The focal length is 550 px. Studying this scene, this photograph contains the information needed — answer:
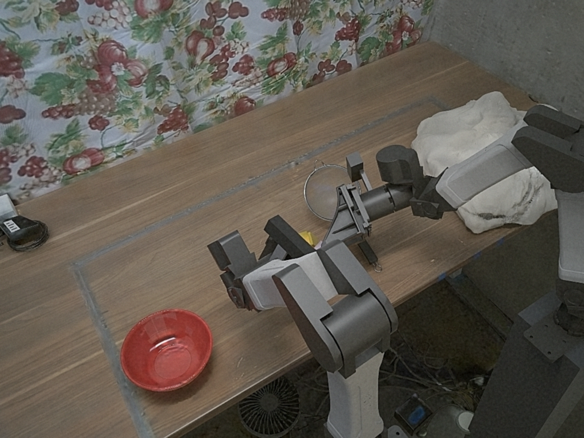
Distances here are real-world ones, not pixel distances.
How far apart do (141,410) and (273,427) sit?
35.02 inches

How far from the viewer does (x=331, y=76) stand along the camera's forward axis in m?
1.672

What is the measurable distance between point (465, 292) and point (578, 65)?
0.983 m

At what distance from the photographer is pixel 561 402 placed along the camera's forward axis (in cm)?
108.3

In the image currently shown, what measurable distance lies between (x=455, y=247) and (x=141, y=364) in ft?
2.219

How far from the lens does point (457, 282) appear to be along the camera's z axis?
213.1 cm

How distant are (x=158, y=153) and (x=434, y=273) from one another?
30.31 inches

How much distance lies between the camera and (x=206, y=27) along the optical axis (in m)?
1.343

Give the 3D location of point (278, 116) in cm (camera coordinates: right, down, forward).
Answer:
(-3.7, -28.4, 152.5)

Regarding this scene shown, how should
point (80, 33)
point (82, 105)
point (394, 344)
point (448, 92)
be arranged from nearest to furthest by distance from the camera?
point (80, 33) → point (82, 105) → point (448, 92) → point (394, 344)

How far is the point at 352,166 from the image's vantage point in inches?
40.63

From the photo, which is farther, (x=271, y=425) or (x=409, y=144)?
(x=271, y=425)

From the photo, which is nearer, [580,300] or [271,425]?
[580,300]

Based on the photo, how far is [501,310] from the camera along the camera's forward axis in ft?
6.767

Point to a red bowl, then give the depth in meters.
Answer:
[171,344], 1.033 meters

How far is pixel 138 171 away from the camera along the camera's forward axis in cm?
139.2

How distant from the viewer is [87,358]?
1.026 metres

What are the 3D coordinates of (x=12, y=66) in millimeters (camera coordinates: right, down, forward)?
(-583, -318, 1146)
